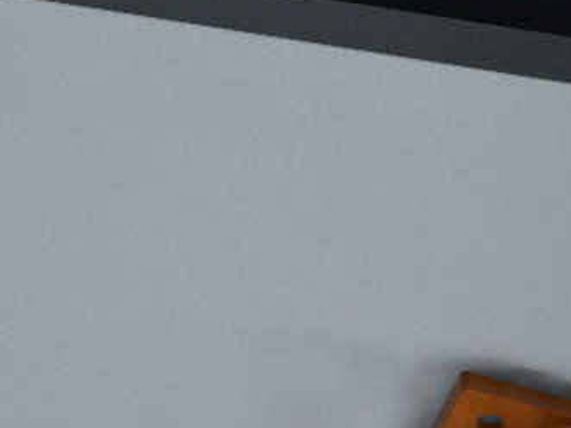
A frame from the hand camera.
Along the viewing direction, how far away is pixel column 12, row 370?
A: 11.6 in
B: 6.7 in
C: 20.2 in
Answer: A: 11.6 in
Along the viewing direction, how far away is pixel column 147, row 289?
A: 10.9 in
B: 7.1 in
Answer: A: 10.9 in
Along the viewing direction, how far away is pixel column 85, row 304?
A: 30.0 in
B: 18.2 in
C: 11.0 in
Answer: C: 11.0 in
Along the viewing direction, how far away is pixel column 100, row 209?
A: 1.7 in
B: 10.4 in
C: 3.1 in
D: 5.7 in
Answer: B: 10.4 in
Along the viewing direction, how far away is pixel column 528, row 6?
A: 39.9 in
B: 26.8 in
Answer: A: 39.9 in
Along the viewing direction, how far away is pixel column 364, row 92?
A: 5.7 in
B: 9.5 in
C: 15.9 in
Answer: B: 9.5 in
